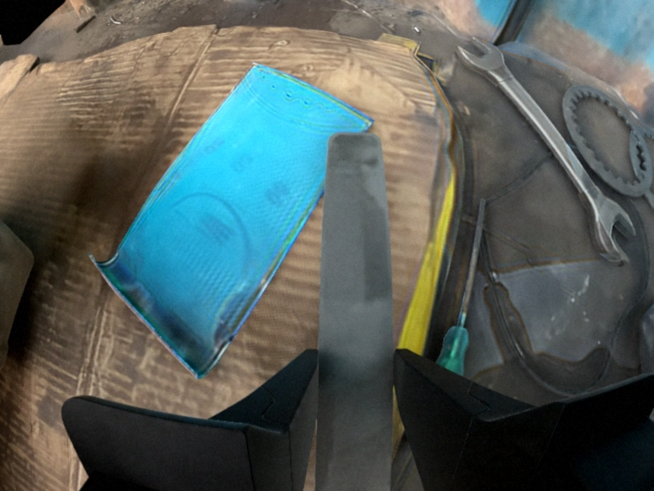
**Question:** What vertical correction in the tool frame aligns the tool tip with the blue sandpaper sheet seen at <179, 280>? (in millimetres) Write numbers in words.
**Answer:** Twelve millimetres up.

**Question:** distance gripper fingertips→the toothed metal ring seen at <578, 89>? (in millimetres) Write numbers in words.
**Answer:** Three hundred fifteen millimetres.

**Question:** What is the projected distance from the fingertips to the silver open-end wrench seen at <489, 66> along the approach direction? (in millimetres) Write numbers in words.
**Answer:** One hundred forty millimetres.

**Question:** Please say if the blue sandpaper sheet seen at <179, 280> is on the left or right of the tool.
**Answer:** Left.

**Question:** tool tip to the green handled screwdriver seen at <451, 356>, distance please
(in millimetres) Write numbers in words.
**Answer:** Seventy-two millimetres.

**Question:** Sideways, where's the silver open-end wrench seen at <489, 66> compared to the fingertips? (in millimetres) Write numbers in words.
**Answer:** One hundred twenty-five millimetres right.

